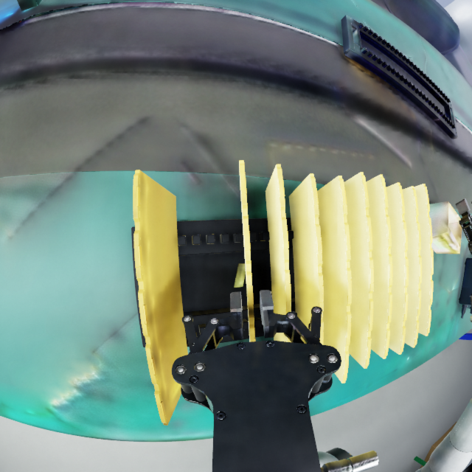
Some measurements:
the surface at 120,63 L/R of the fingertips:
left
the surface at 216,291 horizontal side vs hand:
left
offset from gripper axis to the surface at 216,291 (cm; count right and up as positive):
(-3.4, -7.5)
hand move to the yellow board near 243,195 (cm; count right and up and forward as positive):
(-0.5, 6.7, 4.5)
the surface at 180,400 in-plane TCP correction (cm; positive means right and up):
(-9.0, -21.2)
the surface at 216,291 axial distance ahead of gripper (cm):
10.3
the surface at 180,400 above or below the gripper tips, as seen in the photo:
below
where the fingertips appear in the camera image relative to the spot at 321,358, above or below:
above
